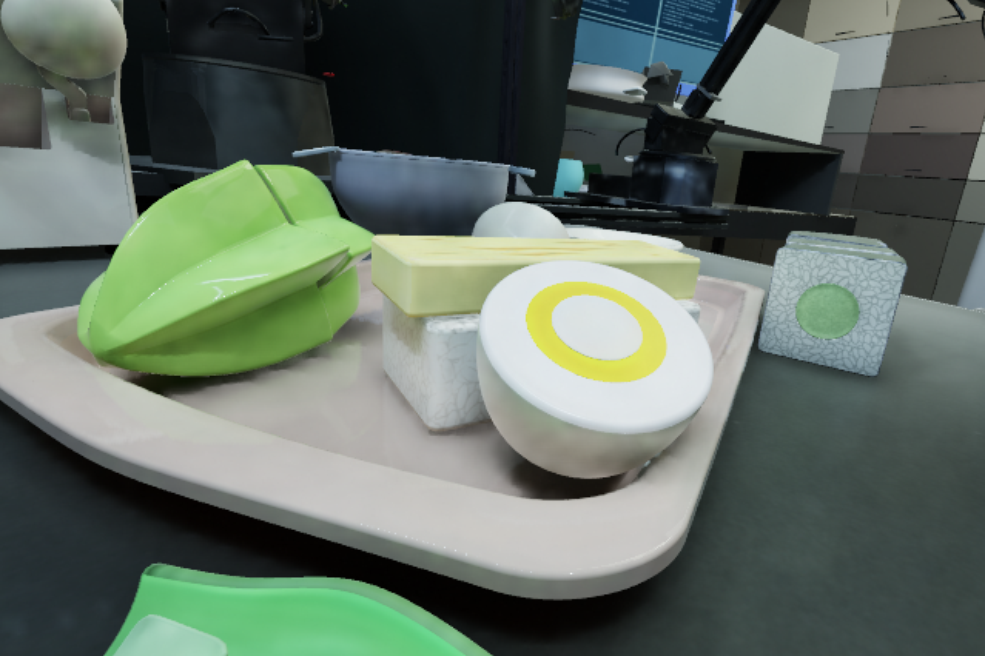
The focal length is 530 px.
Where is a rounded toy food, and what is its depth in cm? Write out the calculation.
Pixel: (605, 381)
Opposite edges: (477, 369), (713, 369)
Size in pixels = 713 - 477 = 236 px
True size ≈ 3.7 cm
Depth = focal length × true size / size in pixels = 530 × 3.7 / 236 = 8.3 cm
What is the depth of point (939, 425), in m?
0.137
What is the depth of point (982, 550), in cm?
8.8
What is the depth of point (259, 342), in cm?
12.0
